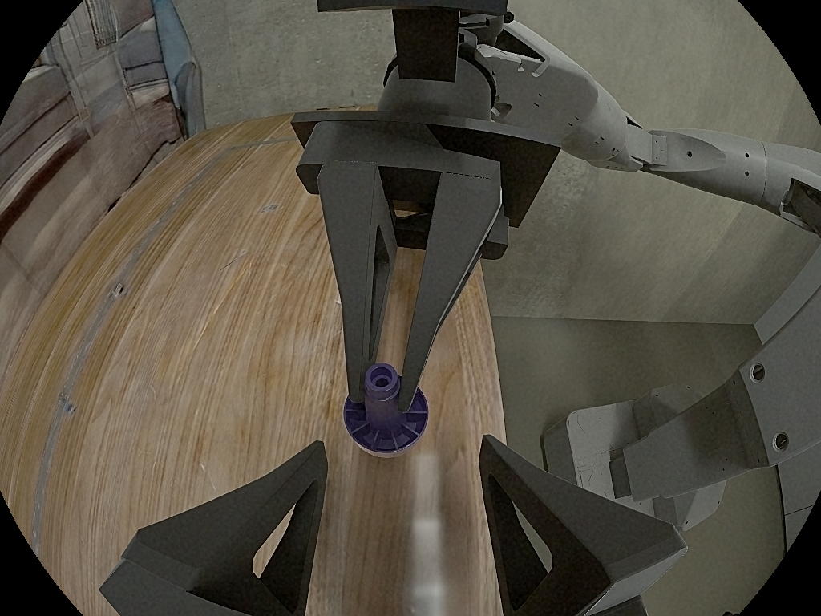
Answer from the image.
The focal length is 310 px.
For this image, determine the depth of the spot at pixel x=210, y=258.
~0.315 m.
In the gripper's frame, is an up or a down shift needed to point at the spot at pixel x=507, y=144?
Up.
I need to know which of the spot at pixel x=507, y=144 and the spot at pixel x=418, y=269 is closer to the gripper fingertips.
The spot at pixel x=507, y=144.
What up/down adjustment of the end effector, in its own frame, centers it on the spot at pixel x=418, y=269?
Up by 0.029 m.
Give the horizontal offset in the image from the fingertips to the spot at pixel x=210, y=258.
Left by 0.235 m.
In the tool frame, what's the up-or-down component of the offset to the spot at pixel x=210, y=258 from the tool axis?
Up by 0.046 m.
